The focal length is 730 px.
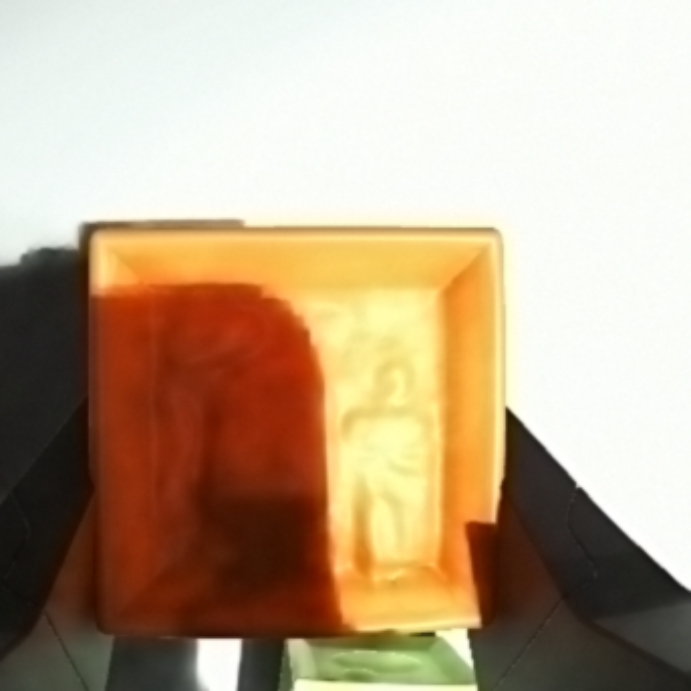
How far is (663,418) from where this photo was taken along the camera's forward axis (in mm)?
254

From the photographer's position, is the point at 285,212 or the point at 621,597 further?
the point at 285,212

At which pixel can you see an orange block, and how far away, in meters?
(222,361), 0.092 meters

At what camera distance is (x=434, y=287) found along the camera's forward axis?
3.76 inches

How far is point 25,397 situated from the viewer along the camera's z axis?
22.7cm

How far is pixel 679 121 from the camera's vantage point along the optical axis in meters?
0.27

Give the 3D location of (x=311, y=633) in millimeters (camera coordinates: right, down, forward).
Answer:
(-4, 38, 90)

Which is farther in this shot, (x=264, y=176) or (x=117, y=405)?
(x=264, y=176)

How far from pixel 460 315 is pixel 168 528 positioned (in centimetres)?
4.8

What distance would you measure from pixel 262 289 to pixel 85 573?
1.70 inches

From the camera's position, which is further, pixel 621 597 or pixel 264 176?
pixel 264 176

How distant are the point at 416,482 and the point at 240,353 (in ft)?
0.09

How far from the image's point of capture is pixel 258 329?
0.09 metres

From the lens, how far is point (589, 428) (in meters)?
0.25

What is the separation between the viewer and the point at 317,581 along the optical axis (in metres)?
0.09

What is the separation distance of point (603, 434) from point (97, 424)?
0.21m

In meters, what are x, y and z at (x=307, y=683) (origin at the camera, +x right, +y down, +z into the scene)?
(-0.008, 0.088, 0.174)

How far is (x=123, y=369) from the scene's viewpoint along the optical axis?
0.09 m
